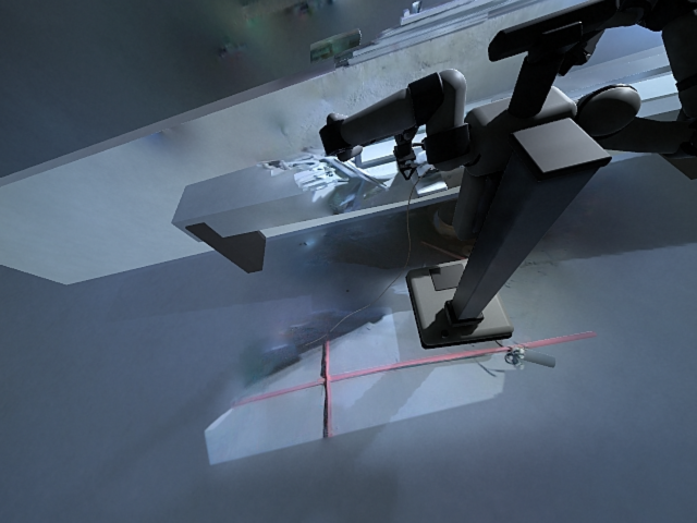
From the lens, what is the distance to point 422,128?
4.020ft

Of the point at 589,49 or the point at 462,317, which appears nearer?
the point at 589,49

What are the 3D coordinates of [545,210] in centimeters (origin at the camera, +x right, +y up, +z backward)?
(41.5, 10.7, -48.6)

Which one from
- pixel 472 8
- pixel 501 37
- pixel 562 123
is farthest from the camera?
pixel 472 8

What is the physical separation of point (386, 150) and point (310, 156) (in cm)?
47.3

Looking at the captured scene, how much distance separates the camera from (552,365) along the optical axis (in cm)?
118.8

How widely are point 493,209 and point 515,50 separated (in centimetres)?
31.2

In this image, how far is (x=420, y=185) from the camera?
1.081 metres

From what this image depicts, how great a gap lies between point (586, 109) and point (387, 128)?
1.270 ft

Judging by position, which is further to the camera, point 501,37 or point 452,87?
point 452,87

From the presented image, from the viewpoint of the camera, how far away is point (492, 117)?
0.493 meters

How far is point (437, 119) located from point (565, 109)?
0.808 feet

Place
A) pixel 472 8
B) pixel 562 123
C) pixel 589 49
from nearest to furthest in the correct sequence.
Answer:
pixel 562 123
pixel 589 49
pixel 472 8

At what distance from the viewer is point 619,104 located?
0.415 meters

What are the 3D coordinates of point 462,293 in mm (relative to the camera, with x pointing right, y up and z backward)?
(500, -141, -1011)

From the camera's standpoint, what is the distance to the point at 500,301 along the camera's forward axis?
49.91 inches

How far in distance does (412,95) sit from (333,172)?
85.4cm

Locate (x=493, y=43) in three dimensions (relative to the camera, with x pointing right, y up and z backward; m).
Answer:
(0.249, 0.374, -0.394)

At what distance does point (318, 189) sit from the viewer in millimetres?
1270

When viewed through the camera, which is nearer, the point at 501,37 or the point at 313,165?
the point at 501,37

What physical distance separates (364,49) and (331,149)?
0.880 m

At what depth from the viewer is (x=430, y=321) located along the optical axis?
4.262 ft

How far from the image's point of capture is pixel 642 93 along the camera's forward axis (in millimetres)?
1011
